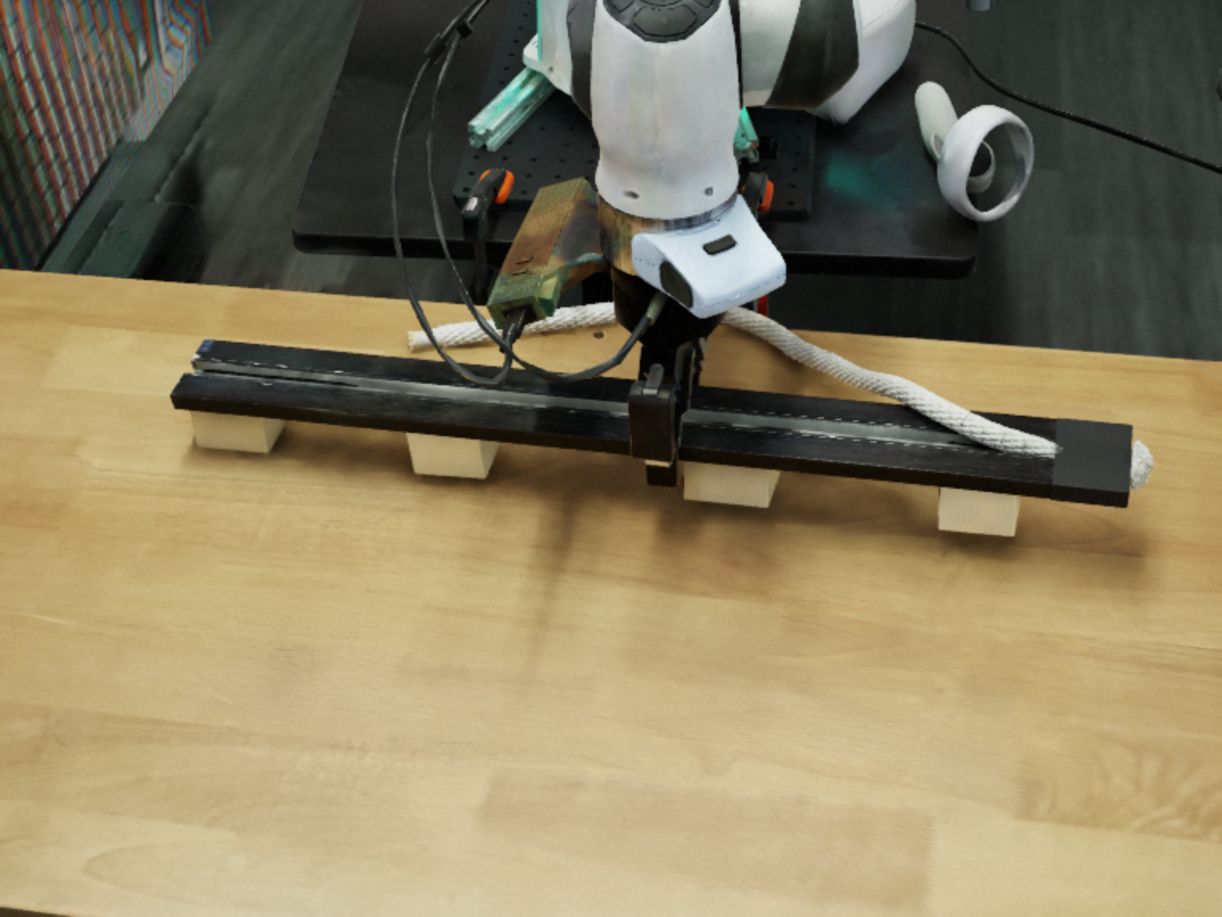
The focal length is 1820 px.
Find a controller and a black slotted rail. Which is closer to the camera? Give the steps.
Controller: at (957, 156), depth ≈ 148.4 cm
Black slotted rail: at (774, 437), depth ≈ 122.7 cm
Depths: 122.7 < 148.4
Closer: black slotted rail
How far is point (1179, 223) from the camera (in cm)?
275.9
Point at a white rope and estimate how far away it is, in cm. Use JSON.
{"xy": [915, 395], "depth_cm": 122.6}
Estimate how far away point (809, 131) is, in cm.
162.8
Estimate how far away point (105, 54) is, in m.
2.63
